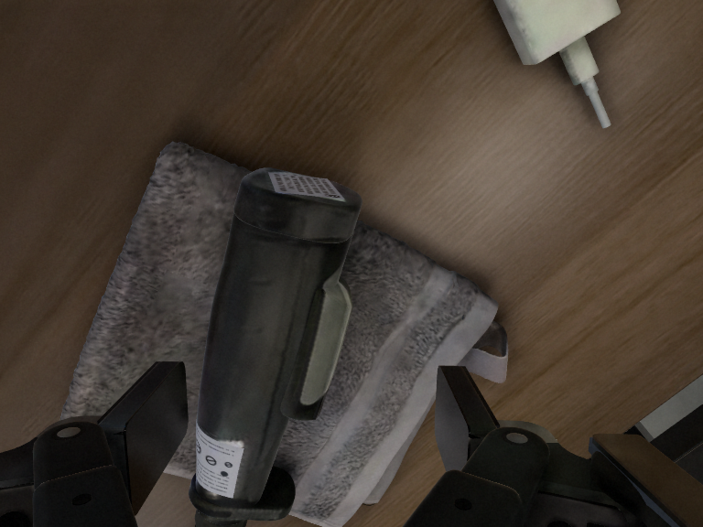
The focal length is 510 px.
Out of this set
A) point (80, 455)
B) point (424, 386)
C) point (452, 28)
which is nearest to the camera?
point (80, 455)

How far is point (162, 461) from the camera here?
4.95 inches

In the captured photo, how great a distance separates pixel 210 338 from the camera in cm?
21.8

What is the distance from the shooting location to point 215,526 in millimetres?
255

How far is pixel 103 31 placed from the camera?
0.225 m

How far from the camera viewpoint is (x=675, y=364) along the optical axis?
0.281 meters

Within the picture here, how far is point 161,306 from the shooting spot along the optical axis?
0.803 ft

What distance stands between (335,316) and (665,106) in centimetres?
17.8

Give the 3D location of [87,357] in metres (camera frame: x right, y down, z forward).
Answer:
(-0.130, 0.046, 0.253)

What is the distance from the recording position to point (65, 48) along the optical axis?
0.227m

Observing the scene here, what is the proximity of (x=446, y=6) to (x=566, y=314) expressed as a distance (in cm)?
16.3

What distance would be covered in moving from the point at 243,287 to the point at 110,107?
0.111 m

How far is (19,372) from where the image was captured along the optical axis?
0.286 metres

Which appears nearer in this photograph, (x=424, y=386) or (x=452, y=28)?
(x=452, y=28)

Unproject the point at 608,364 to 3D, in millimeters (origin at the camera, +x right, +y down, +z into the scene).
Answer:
(141, 56, 282)

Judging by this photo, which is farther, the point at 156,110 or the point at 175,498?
the point at 175,498

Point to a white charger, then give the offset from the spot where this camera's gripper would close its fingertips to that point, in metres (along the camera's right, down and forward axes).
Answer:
(531, 30), offset (0.083, -0.129, 0.054)

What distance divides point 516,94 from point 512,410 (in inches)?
6.77
